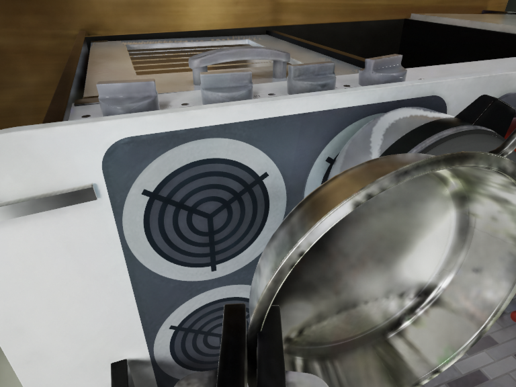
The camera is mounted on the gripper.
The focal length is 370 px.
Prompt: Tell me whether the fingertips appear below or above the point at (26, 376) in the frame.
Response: above

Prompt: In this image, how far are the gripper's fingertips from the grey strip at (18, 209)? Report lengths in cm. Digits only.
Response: 16.2

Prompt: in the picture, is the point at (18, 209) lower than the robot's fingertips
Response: no

